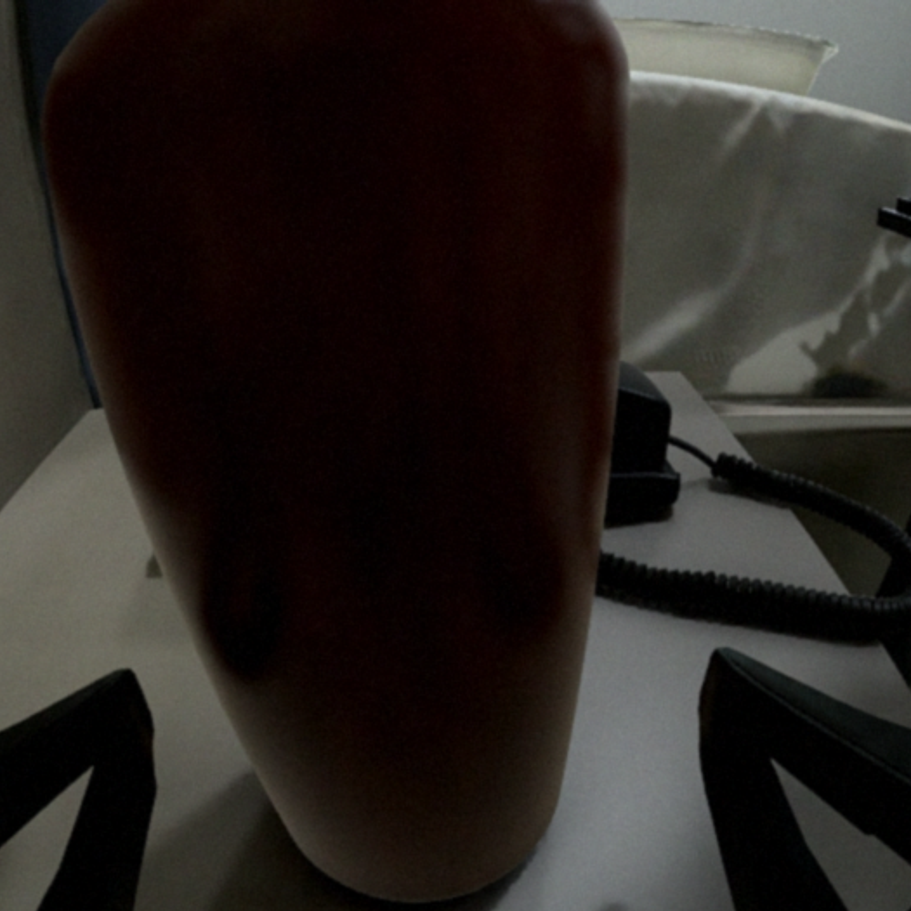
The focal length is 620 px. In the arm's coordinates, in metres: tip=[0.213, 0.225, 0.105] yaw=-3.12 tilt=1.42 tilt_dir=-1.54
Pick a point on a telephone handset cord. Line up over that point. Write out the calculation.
Telephone handset cord: at (759, 481)
Spot straight below the gripper: (438, 852)
Gap right in the picture ≈ 0.142 m
Gap up in the picture ≈ 0.138 m
Picture right, in the arm's axes = (cos(yaw), sin(yaw)) = (cos(-3.12), sin(-3.12)) = (-1.000, -0.022)
Picture up, in the arm's axes = (-sin(yaw), cos(yaw)) = (0.022, -1.000)
Move = gap right × picture right + gap up × picture up = 0.142 × (-1.000, -0.022) + 0.138 × (0.022, -1.000) = (-0.139, -0.141) m
Target = tip + move = (0.213, 0.225) + (-0.139, -0.141) = (0.074, 0.084) m
Length of the move = √((-0.139)² + (-0.141)²) = 0.198 m
Lined up before moving (within 0.02 m)? 0.198 ≥ 0.02, so no
